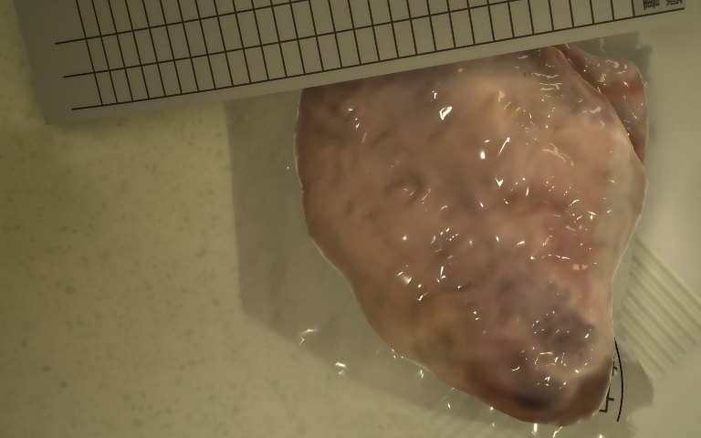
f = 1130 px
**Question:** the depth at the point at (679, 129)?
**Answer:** Approx. 20.0 in.

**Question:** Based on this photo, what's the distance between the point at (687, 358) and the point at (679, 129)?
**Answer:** Approx. 4.0 in.

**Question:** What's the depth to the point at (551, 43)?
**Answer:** Approx. 18.5 in.

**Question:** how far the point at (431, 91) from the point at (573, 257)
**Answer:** Approx. 3.7 in.

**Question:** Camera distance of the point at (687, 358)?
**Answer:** Approx. 18.9 in.

